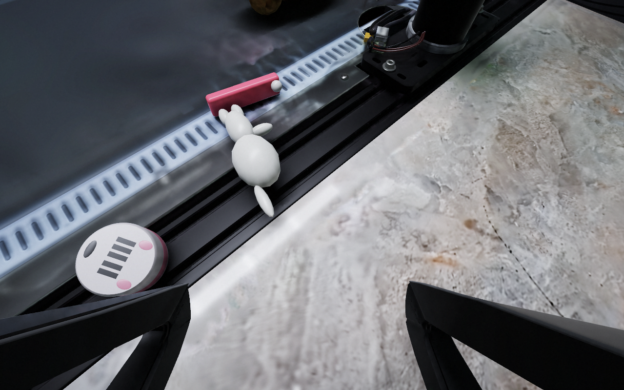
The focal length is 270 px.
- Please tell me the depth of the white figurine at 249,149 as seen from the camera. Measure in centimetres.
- Approx. 20.2 centimetres.
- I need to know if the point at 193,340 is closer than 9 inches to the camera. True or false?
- True.
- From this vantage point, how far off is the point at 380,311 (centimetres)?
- Approx. 18.6 centimetres.
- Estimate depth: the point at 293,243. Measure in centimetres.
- Approx. 20.7 centimetres.
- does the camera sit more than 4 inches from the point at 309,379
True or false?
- True.
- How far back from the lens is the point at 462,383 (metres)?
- Approx. 0.068 metres.
